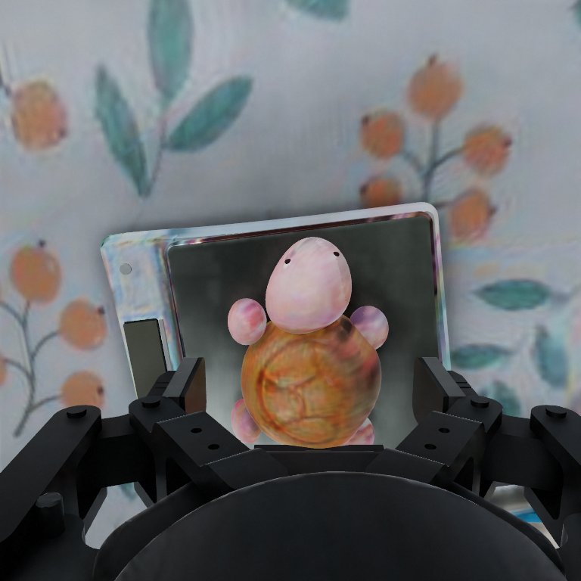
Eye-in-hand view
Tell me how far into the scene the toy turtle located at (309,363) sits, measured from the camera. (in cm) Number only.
18.5

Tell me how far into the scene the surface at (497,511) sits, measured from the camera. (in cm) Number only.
10.8

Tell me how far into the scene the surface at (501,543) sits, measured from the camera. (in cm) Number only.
6.6

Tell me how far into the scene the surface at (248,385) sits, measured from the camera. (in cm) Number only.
19.8

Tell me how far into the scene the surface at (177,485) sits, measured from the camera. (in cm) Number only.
13.4

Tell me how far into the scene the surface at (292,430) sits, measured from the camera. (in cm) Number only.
19.3

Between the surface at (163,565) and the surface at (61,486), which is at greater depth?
surface at (61,486)

